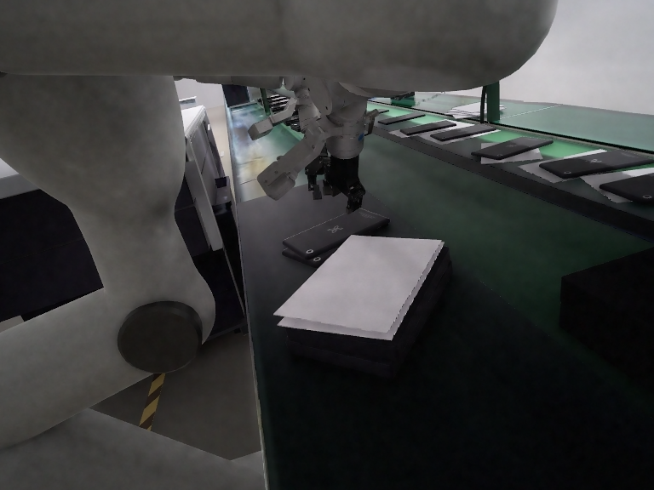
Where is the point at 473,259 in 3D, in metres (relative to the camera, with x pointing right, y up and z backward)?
(0.251, -0.024, -0.716)

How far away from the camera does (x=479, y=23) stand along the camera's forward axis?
0.501 ft

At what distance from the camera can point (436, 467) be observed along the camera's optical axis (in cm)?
38.4

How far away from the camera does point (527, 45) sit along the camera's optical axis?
6.75 inches

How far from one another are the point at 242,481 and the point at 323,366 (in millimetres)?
388

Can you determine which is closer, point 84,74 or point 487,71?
point 487,71

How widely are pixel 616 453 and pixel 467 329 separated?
0.206m

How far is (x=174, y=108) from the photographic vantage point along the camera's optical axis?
18.76 inches

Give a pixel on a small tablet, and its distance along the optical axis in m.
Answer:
(494, 151), 1.228 m

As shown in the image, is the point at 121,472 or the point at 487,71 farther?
the point at 121,472

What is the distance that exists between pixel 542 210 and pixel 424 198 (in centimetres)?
27.0

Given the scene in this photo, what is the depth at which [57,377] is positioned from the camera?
0.527 m

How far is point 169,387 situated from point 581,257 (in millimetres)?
1608

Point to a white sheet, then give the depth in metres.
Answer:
[363,298], 0.538 metres

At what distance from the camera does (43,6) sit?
0.188 metres

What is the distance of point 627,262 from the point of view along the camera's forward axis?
0.503 m

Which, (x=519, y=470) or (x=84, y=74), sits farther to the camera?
(x=519, y=470)

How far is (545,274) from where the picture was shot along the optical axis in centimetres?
63.6

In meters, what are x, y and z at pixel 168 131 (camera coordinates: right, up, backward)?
(-0.173, 0.124, -0.453)
